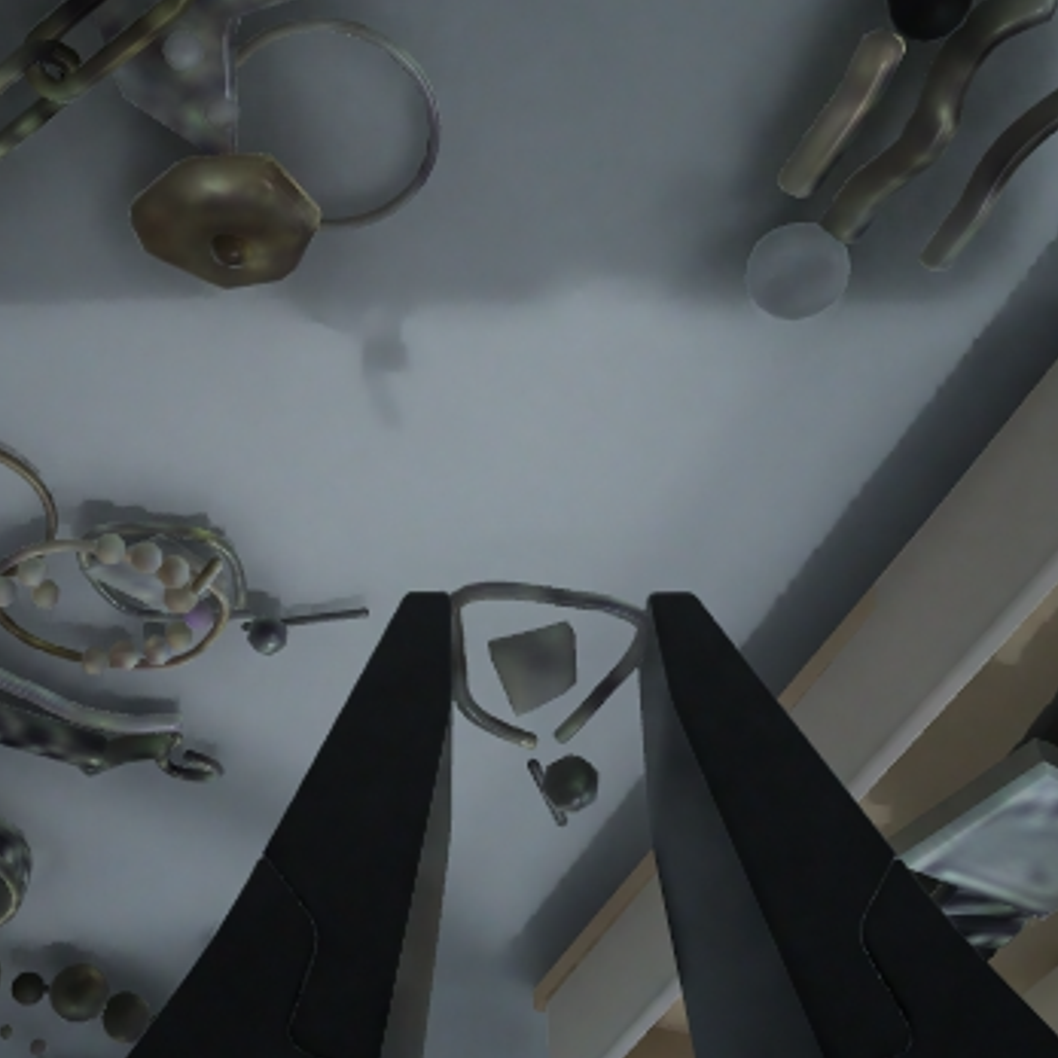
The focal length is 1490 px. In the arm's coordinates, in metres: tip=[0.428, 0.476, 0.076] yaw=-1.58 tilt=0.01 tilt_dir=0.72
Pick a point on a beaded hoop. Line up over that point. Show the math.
Beaded hoop: at (92, 663)
Going straight down, the gripper lands at: (512, 361)
Error right in the picture ≈ -0.052 m
Error up in the picture ≈ -0.044 m
Picture right, in the arm's axes = (cos(yaw), sin(yaw)) = (cos(-1.58), sin(-1.58)) = (-0.009, -1.000)
Picture up, in the arm's axes = (-sin(yaw), cos(yaw)) = (1.000, -0.009)
Move = error right × picture right + error up × picture up = -0.052 × (-0.009, -1.000) + (-0.044) × (1.000, -0.009) = (-0.044, 0.052) m
Goal = tip + move = (0.428, 0.476) + (-0.044, 0.052) = (0.384, 0.528) m
Distance to move = √((-0.044)² + 0.052²) = 0.068 m
Lined up already (within 0.02 m)? 0.068 ≥ 0.02, so no
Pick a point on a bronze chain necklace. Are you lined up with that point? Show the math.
Bronze chain necklace: at (47, 44)
Going straight down, the gripper lands at: (512, 361)
Error right in the picture ≈ -0.043 m
Error up in the picture ≈ 0.039 m
Picture right, in the arm's axes = (cos(yaw), sin(yaw)) = (cos(-1.58), sin(-1.58)) = (-0.009, -1.000)
Picture up, in the arm's axes = (-sin(yaw), cos(yaw)) = (1.000, -0.009)
Move = error right × picture right + error up × picture up = -0.043 × (-0.009, -1.000) + 0.039 × (1.000, -0.009) = (0.039, 0.043) m
Goal = tip + move = (0.428, 0.476) + (0.039, 0.043) = (0.467, 0.519) m
Distance to move = √(0.039² + 0.043²) = 0.058 m
Lined up (within 0.02 m)? 0.058 ≥ 0.02, so no
